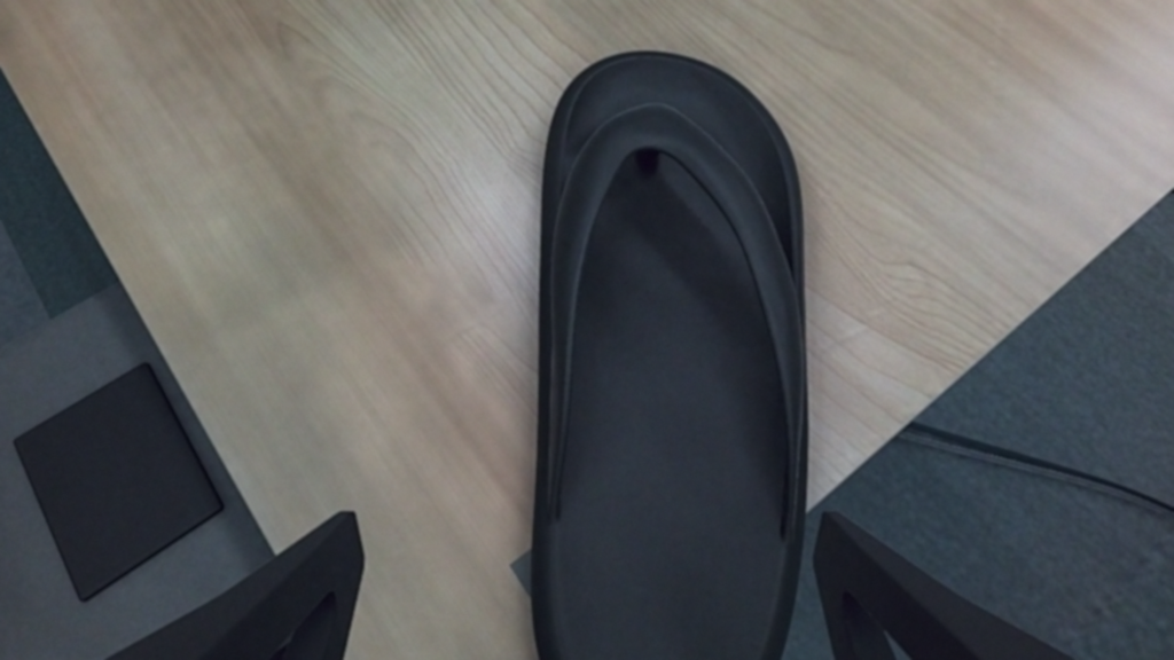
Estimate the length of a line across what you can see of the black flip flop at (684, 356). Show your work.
Physical size ≈ 9.8 cm
Endpoints: (537, 353), (806, 360)
Apparent size = √((806 − 537)² + (360 − 353)²) = 269 px
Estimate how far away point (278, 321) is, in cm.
28.5
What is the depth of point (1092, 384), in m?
0.924
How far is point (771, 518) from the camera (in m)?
0.229
